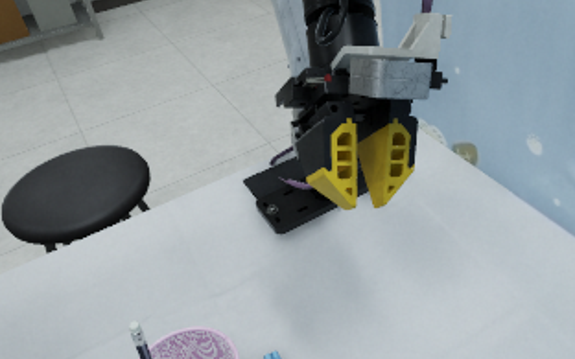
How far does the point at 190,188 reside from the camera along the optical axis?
1988 millimetres

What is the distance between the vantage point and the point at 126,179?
129.8cm

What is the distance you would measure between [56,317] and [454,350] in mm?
431

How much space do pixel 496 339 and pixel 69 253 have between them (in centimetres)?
51.9

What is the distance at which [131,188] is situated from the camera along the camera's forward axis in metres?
1.274

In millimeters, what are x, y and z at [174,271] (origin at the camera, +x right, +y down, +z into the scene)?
(-129, 107, 660)

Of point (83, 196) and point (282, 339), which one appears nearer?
point (282, 339)

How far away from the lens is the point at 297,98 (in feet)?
1.267

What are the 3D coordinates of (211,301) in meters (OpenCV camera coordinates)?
(-0.081, 0.133, 0.616)

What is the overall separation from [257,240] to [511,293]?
1.000 feet

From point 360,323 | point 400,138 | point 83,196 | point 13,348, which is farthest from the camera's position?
point 83,196

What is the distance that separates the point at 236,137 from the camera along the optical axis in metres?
2.203

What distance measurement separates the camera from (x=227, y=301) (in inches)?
24.08

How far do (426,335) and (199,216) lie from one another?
33.8cm

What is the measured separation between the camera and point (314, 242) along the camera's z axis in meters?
0.658

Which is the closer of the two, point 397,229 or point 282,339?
point 282,339

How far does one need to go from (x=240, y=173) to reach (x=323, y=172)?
422 millimetres

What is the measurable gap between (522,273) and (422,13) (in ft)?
1.183

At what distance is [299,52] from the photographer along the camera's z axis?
62.3 cm

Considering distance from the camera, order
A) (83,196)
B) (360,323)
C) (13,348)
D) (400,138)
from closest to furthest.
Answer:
(400,138), (360,323), (13,348), (83,196)

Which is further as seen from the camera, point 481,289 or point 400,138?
point 481,289

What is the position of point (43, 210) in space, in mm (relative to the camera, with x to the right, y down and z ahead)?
(-521, 65, 1252)

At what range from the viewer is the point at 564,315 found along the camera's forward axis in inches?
20.46
